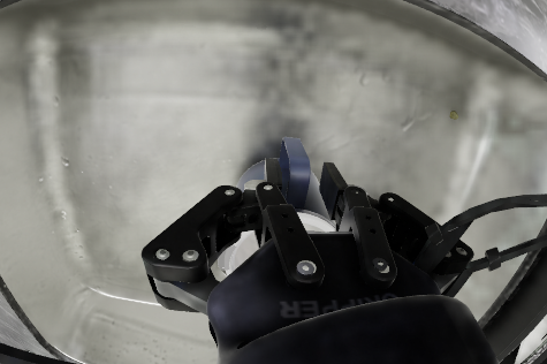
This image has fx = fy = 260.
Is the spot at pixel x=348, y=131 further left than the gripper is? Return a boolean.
false
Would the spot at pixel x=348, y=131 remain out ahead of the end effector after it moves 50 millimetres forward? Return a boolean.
true
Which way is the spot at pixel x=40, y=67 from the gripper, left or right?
Left, no doubt.
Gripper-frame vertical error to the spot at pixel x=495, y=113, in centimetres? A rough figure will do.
Shift 5 centimetres up.
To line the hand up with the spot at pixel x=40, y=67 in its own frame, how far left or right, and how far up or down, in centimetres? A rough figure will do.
It's 26 centimetres to the left and 9 centimetres up.
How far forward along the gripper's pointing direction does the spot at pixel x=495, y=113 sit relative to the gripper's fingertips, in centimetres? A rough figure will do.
Looks like 5 centimetres.
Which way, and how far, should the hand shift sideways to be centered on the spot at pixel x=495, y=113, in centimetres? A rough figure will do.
Just about 24 centimetres to the right.
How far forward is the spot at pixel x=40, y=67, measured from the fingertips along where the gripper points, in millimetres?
Something like 73 millimetres.
